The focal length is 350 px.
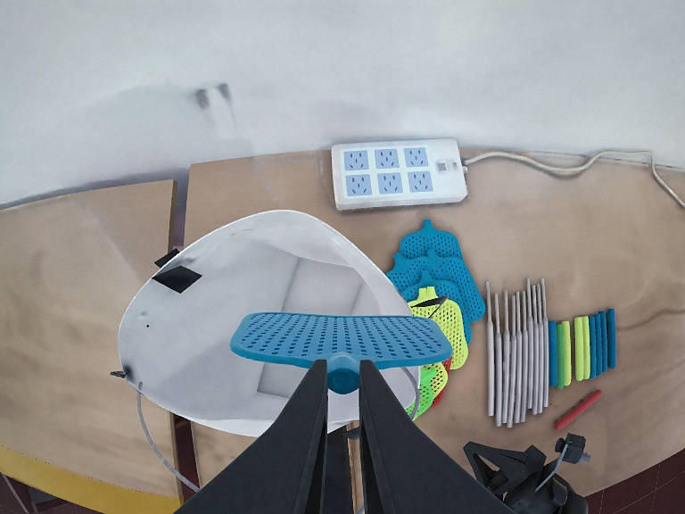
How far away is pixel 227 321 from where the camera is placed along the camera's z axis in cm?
35.7

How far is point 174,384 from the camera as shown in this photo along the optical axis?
27.4cm

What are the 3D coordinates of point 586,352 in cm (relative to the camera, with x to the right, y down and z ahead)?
(38.6, 15.2, 44.9)

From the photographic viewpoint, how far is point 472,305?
475mm

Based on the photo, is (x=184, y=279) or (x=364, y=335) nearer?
(x=364, y=335)

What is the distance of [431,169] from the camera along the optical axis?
0.486m

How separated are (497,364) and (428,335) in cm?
37.1

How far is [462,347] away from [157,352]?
1.260ft

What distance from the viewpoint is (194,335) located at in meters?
0.312

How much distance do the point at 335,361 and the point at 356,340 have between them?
0.043m

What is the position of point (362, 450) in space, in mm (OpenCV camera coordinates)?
(5, 48, 78)

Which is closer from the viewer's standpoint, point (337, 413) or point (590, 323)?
point (337, 413)

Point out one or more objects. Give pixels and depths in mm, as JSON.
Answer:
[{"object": "white power strip", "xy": [430, 178], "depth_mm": 484}, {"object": "grey telescopic rod", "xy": [498, 367], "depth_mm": 455}]

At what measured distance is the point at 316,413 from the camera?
6.2 centimetres

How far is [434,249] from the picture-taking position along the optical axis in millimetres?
491

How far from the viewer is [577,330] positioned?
0.458 m

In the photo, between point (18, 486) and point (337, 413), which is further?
point (18, 486)

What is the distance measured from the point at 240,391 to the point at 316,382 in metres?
0.336
